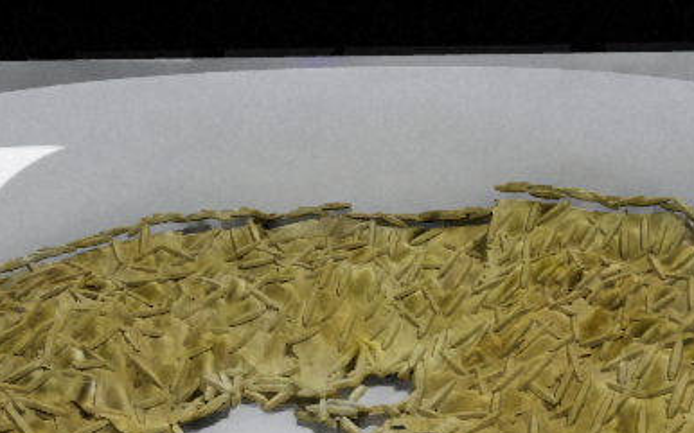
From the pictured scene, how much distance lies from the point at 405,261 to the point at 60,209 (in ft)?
0.212

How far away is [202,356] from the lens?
0.167m

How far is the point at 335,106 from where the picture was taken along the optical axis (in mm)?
209

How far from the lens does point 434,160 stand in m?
0.203

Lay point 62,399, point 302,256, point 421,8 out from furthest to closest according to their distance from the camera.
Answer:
1. point 421,8
2. point 302,256
3. point 62,399

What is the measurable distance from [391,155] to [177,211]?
43 mm

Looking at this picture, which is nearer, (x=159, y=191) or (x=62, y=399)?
(x=62, y=399)

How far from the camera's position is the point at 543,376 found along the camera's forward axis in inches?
6.08

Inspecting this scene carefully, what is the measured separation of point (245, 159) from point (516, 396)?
0.253 ft

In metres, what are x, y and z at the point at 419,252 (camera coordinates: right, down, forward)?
(0.014, 0.007, 0.193)

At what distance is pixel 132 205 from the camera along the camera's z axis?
0.196 m

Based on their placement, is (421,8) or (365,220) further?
(421,8)

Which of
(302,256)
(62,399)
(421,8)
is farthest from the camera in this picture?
(421,8)

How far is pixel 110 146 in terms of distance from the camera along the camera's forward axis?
0.200 meters

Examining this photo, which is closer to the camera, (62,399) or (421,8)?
(62,399)

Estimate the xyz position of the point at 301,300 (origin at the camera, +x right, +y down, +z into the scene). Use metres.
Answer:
(-0.008, 0.014, 0.176)

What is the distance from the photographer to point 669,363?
5.83 inches

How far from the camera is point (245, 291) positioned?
0.582ft

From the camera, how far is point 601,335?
157 millimetres

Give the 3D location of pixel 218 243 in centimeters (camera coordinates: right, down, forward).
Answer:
(-2.4, 0.5, 19.3)

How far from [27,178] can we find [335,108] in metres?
0.061
